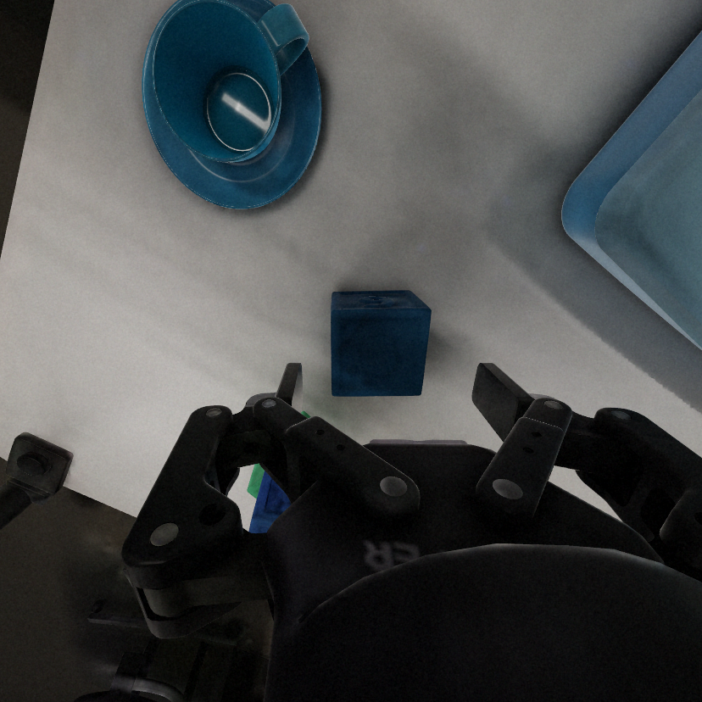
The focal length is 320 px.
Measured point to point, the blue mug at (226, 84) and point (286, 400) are 7.0 inches apart.
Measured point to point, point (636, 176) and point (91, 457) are 15.7 inches apart.
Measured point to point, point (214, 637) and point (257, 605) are 9.1 inches apart.
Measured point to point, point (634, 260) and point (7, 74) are 50.3 inches apart.
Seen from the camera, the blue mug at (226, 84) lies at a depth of 6.9 inches.
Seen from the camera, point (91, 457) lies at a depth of 10.4 inches.
